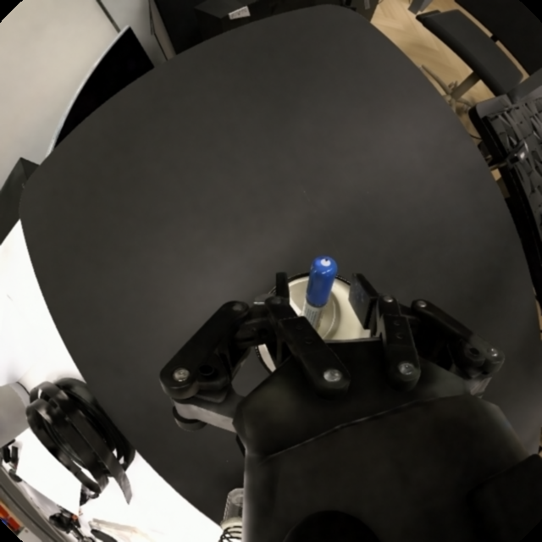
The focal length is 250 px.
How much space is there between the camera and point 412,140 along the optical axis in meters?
0.269

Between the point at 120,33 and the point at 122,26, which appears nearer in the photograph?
the point at 120,33

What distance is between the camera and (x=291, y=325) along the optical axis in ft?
0.314

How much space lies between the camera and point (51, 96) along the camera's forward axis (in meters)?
0.555

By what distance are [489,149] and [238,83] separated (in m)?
0.433

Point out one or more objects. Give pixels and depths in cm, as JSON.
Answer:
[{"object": "black strap roll", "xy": [52, 418], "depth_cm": 21.9}]

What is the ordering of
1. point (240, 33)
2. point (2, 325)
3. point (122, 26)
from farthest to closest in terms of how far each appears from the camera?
1. point (122, 26)
2. point (2, 325)
3. point (240, 33)

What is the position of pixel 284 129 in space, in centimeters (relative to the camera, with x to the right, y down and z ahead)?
(1.7, -16.8, 27.0)

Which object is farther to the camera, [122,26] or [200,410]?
[122,26]

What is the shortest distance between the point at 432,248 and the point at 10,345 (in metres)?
0.750

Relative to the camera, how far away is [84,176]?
10.72 inches

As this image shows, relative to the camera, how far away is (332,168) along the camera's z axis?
0.888ft

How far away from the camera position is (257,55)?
0.267 meters

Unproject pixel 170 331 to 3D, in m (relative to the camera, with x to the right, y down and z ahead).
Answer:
(-0.118, 0.071, 0.275)

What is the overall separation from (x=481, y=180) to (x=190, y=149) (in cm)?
41.0

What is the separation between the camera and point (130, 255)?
10.78 inches

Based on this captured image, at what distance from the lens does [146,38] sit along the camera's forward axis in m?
0.664

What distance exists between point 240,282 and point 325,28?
0.418 m
